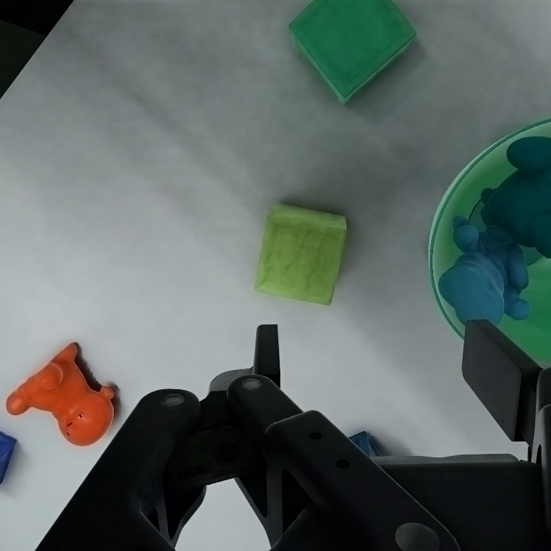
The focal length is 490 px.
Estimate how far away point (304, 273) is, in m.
0.331
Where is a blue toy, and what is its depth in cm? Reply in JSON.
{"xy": [495, 290], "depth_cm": 29.6}
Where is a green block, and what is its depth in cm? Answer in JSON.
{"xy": [364, 51], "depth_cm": 29.0}
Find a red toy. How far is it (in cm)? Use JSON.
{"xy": [69, 406], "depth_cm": 40.9}
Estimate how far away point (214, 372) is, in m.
0.421
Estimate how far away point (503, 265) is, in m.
0.330
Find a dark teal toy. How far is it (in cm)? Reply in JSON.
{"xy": [550, 209], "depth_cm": 30.1}
